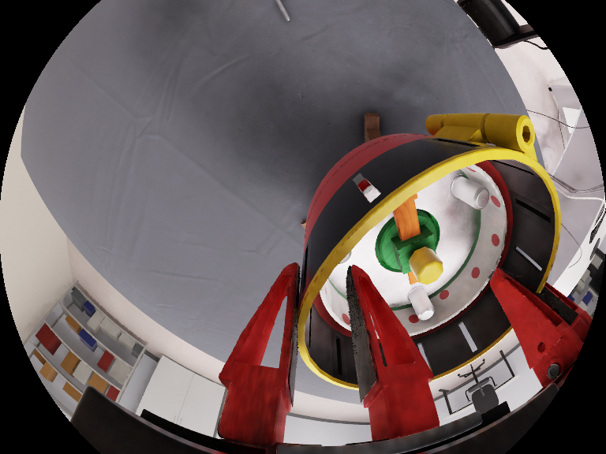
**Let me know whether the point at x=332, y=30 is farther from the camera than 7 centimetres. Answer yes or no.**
yes

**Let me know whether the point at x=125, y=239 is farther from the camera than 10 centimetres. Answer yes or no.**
yes

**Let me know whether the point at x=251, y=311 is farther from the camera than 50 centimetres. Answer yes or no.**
no

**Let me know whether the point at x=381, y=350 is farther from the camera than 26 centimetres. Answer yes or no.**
no

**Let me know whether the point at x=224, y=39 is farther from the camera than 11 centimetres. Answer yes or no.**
yes

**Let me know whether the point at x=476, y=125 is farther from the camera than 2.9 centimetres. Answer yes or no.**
yes

